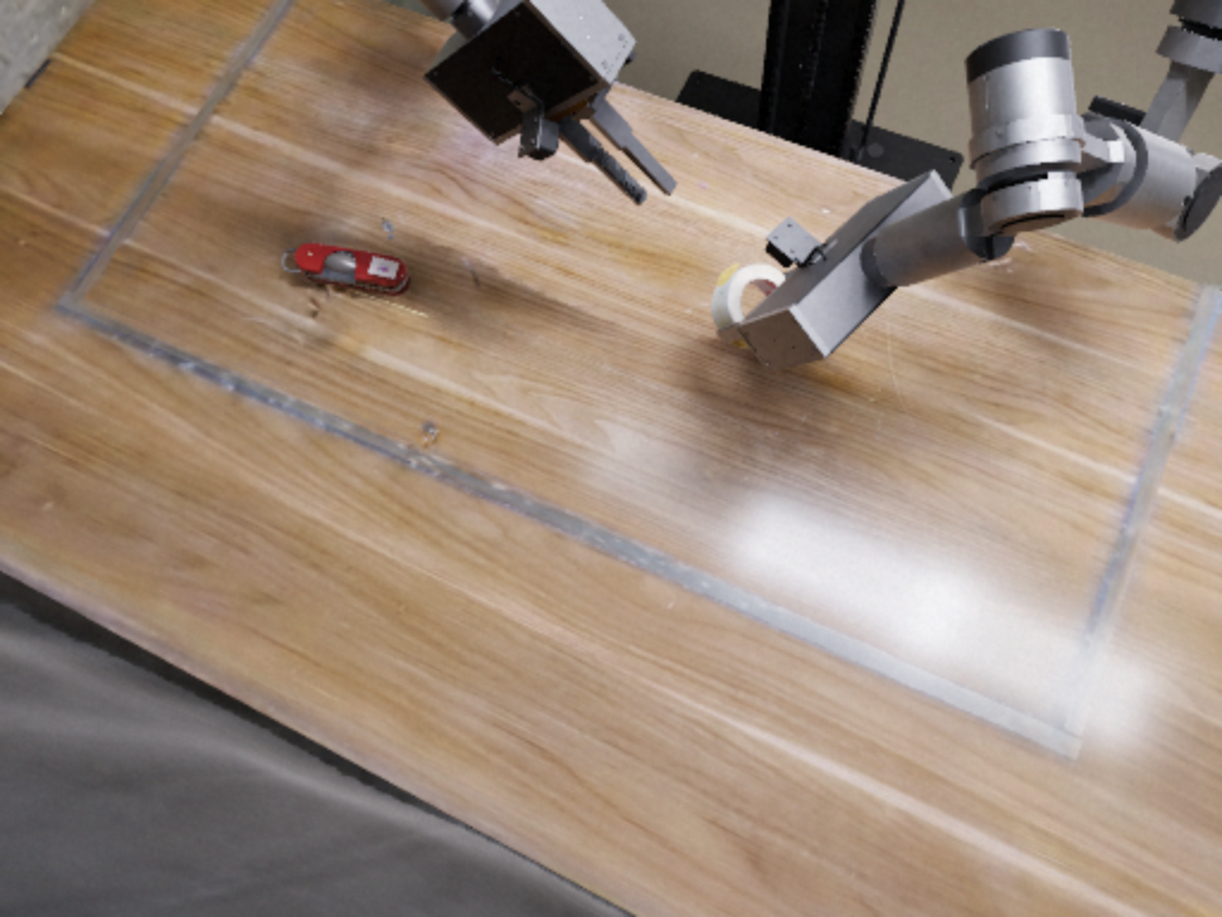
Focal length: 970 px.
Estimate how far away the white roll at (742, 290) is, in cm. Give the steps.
Real size: about 6.4 cm
Edges: (714, 317), (770, 265)
Size in the image = sqrt((770 - 714)^2 + (317 - 265)^2) = 76 px
Depth = focal length * real size / size in the image = 970 * 6.4 / 76 = 81.7 cm
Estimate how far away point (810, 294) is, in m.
0.64
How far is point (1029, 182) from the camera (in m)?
0.51
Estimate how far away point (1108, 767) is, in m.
0.78
